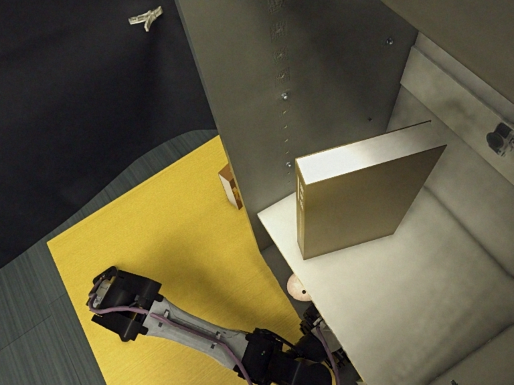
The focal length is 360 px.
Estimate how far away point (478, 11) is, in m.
0.089
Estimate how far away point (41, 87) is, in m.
1.351
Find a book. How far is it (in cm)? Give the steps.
Location: (342, 206)
Endpoints: (296, 210), (431, 171)
Size in the image = √((431 - 296)² + (210 - 171)²) = 141 px
Physical size ≈ 17.3 cm
Depth = focal length · physical size / size in the image = 360 · 17.3 / 141 = 44.2 cm
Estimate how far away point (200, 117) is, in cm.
202.8
